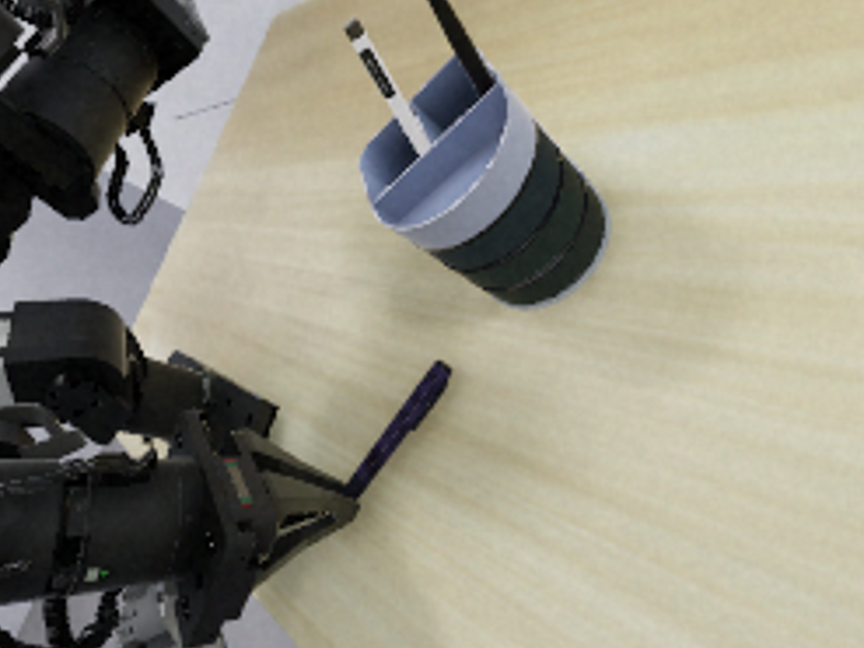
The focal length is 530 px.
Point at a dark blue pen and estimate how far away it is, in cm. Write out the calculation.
Location: (383, 450)
Opposite edges: (349, 497), (448, 364)
Apparent span = √((448 - 349)² + (497 - 364)²) = 166 px
Real span ≈ 10.1 cm
Depth = focal length × real span / apparent span = 530 × 10.1 / 166 = 32.2 cm
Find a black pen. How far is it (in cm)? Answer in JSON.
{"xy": [480, 82], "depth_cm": 22.2}
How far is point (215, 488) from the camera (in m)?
0.247
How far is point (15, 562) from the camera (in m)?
0.201
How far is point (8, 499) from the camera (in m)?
0.205
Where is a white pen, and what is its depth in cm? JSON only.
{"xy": [362, 43], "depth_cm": 23.3}
